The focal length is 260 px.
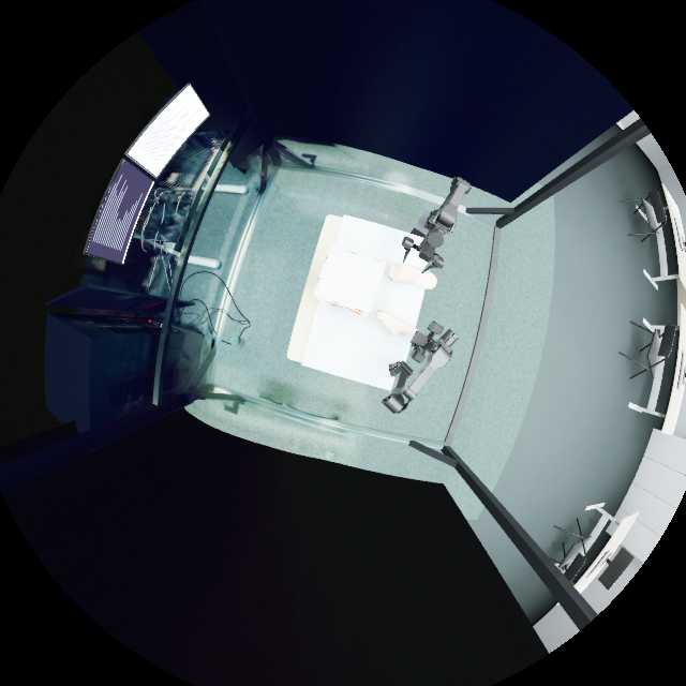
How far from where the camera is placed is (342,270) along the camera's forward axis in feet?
3.560

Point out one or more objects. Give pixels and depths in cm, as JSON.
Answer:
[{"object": "slipper", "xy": [401, 272], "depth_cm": 119.5}]

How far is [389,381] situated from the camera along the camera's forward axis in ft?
4.192

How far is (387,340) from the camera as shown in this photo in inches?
49.97

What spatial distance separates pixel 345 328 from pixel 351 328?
0.026 m

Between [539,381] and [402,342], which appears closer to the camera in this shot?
[402,342]

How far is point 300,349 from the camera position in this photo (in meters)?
1.295

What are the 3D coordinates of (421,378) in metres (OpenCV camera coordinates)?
(0.277, 0.126, 0.870)

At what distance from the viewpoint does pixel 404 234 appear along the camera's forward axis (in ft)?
4.083

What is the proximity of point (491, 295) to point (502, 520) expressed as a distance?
1.648 meters

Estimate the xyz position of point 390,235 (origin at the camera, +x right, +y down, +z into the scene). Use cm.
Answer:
(24.9, -56.2, 124.6)

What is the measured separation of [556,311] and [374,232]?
2028 millimetres

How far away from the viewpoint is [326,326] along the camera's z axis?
126.9 centimetres

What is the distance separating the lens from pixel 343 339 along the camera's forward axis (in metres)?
1.271

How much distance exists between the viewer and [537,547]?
0.646 metres

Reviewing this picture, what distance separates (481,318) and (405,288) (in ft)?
3.280

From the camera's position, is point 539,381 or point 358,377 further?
point 539,381

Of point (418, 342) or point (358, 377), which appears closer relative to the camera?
point (418, 342)
